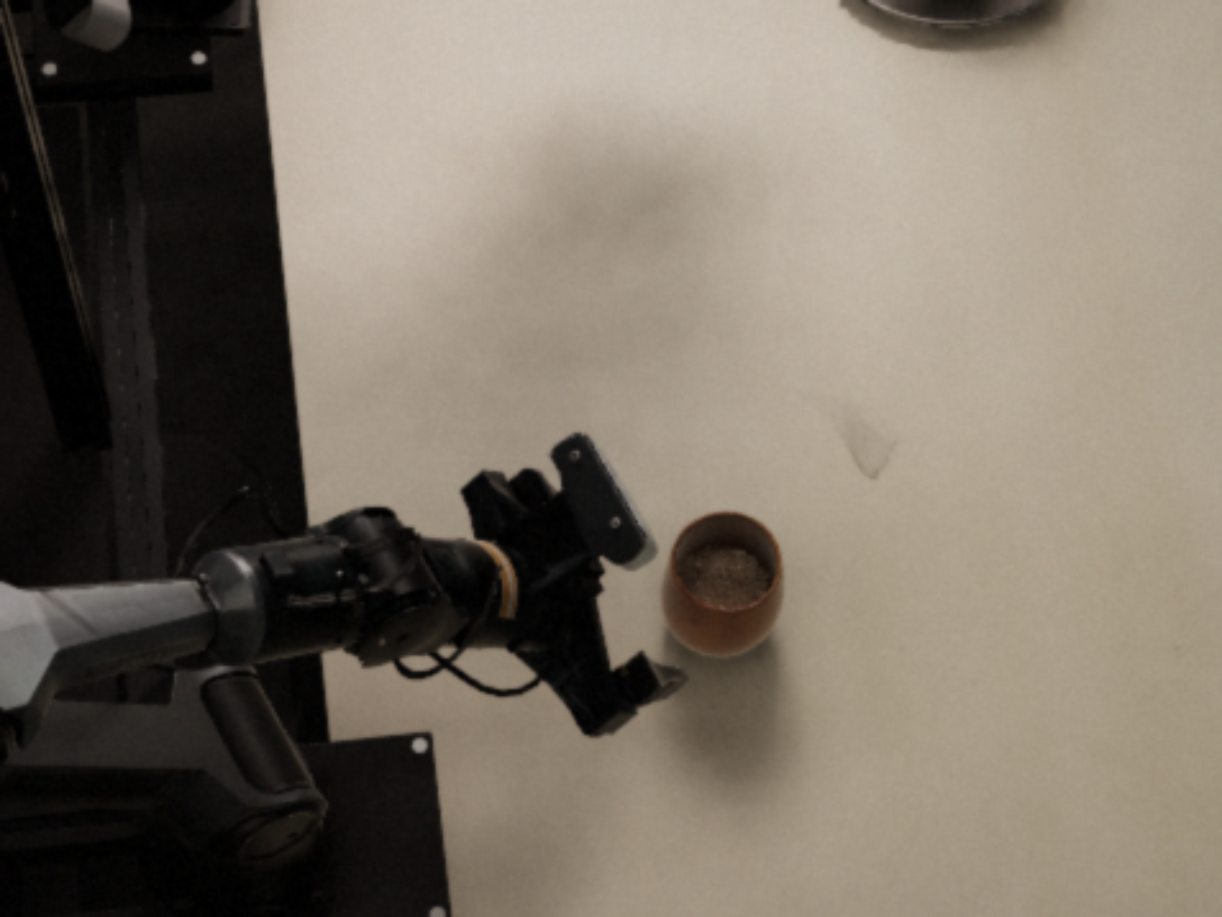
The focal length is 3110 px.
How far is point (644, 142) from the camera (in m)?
2.02
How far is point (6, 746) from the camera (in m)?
1.40
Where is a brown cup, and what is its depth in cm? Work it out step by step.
Position in the image: (708, 585)
Endpoints: (722, 512), (722, 655)
Size in pixels = 655 - 512 = 143 px
True size: about 8.5 cm
Distance = focal length * true size / size in pixels = 3110 * 8.5 / 143 = 184.9 cm
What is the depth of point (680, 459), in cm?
193.2
